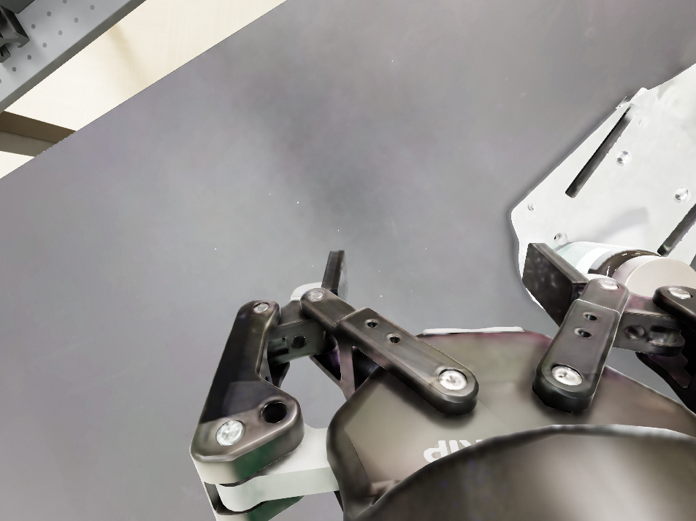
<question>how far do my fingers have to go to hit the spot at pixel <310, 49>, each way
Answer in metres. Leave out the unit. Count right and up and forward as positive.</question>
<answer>[-0.096, 0.113, 0.300]</answer>
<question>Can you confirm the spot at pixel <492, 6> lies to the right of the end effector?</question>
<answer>yes</answer>
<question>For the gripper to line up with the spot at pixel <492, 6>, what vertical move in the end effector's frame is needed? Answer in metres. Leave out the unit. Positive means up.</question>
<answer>0.154</answer>
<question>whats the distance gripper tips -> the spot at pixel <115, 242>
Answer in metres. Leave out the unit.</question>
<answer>0.441</answer>
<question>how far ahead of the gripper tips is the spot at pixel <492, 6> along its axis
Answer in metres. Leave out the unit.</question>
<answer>0.297</answer>
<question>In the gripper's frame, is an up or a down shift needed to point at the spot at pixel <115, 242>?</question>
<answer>down</answer>
